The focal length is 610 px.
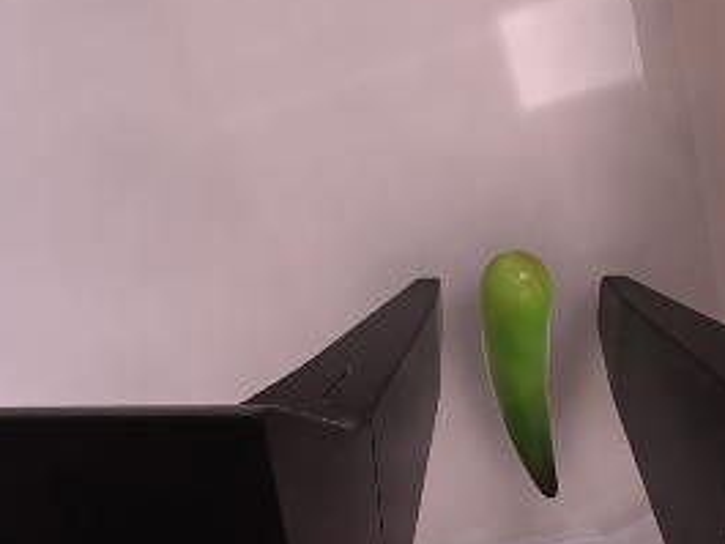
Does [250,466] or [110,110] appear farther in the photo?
[110,110]

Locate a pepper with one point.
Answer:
(526, 280)

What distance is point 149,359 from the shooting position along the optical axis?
5.24 inches

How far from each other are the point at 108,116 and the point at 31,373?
0.061 meters

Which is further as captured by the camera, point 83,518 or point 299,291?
point 299,291

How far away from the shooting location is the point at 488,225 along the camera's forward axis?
10.8 centimetres

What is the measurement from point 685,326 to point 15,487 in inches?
2.90

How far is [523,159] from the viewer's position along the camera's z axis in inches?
3.99

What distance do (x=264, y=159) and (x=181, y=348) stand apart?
45mm

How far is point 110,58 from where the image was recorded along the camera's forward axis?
10.6 cm

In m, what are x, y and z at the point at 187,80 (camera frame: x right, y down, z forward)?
(-0.028, -0.032, 0.106)

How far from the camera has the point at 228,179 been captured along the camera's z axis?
11.2cm

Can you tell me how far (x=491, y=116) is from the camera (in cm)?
9.9

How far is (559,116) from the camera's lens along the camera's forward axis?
9.7cm

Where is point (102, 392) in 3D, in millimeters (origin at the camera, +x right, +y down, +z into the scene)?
(-53, 25, 139)

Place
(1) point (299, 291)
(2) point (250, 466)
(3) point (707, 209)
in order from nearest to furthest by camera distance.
(2) point (250, 466) → (3) point (707, 209) → (1) point (299, 291)

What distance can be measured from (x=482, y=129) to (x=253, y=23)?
4.0 centimetres

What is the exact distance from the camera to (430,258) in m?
0.112
